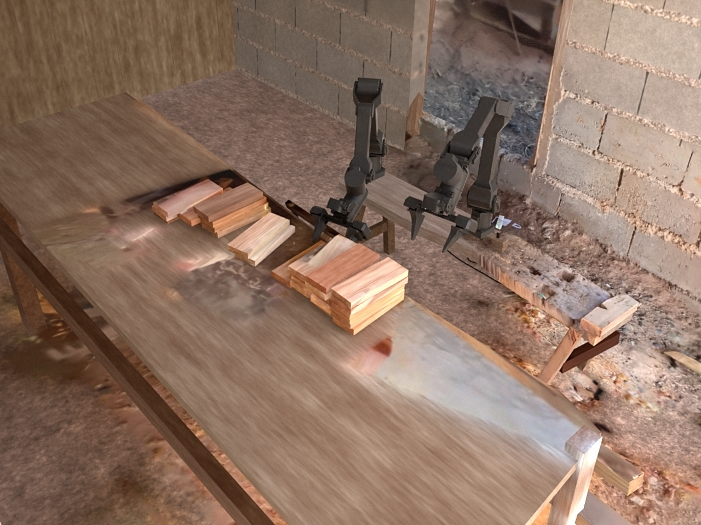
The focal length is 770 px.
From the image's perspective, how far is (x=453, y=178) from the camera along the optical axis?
180.2 centimetres

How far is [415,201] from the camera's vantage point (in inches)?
75.12

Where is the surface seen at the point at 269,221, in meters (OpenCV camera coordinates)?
(-0.234, -0.120, 2.228)

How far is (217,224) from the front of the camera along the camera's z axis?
2.19 m

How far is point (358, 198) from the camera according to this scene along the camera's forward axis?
2.19 metres

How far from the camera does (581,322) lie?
95.51 inches

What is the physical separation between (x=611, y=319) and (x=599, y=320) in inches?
1.62

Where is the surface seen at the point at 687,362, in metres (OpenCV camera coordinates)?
(1.313, 0.391, 2.991)

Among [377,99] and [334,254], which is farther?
[377,99]

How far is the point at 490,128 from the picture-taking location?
208.0 centimetres

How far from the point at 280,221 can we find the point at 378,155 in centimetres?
45.3

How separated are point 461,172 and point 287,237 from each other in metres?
0.61

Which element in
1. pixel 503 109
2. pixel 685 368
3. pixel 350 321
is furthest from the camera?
pixel 685 368

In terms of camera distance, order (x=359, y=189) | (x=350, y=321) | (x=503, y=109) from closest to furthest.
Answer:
1. (x=350, y=321)
2. (x=503, y=109)
3. (x=359, y=189)

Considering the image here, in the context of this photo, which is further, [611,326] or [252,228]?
[611,326]

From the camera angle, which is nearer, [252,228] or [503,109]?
[503,109]

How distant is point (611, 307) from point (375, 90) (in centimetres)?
103.1

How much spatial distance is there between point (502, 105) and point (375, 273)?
0.56m

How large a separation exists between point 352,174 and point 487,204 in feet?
1.28

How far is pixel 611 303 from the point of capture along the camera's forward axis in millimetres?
2487

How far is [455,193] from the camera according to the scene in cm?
187.5

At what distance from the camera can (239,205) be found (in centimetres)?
223.4

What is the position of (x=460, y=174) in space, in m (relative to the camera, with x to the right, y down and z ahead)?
(0.261, -0.211, 1.828)
